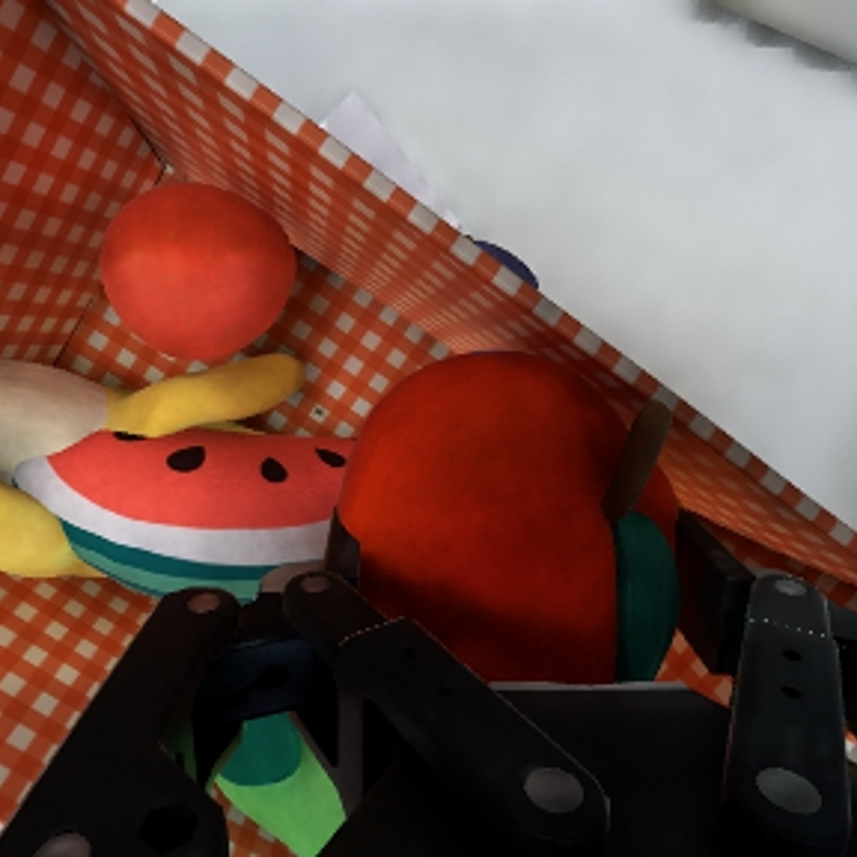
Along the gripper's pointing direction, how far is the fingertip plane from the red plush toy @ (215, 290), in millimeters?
19

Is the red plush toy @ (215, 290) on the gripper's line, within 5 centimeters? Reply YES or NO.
NO

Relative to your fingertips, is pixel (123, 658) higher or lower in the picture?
lower

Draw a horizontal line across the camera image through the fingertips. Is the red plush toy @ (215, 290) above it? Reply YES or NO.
YES

